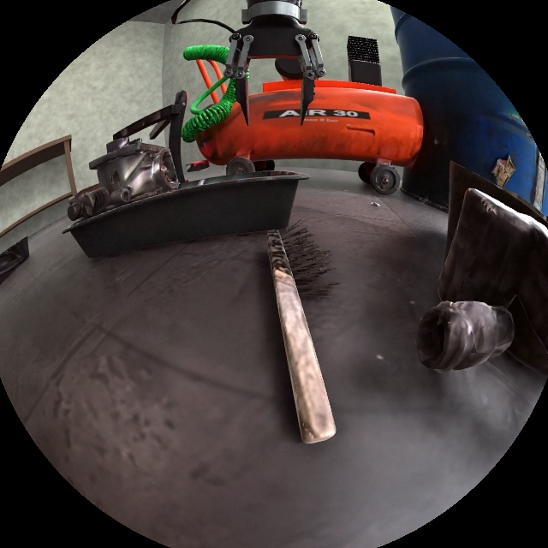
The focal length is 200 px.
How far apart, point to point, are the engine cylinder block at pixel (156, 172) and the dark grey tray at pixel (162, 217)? 11.8 cm
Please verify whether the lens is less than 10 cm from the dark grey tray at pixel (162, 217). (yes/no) No
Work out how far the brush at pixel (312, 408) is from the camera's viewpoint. 6.1 cm
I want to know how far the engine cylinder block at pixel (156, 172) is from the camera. 25.3 cm
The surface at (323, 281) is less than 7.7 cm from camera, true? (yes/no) No
